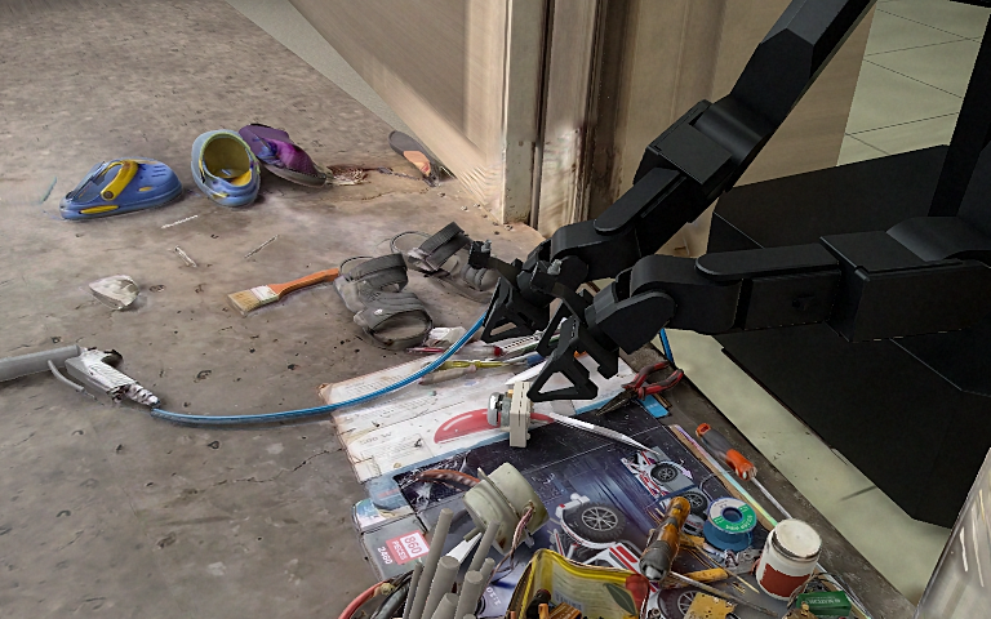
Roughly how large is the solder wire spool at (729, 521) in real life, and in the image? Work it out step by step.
True size ≈ 6.0 cm
Edges: (724, 550), (735, 497)
Apparent size = √((735 - 724)² + (550 - 497)²) = 54 px
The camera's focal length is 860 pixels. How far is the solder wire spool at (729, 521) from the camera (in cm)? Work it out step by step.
Depth = focal length × true size / apparent size = 860 × 6.0 / 54 = 95.6 cm
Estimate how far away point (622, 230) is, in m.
1.072
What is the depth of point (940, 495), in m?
1.059
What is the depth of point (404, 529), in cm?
95.7
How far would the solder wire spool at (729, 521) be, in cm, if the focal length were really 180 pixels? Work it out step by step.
Depth = focal length × true size / apparent size = 180 × 6.0 / 54 = 20.0 cm
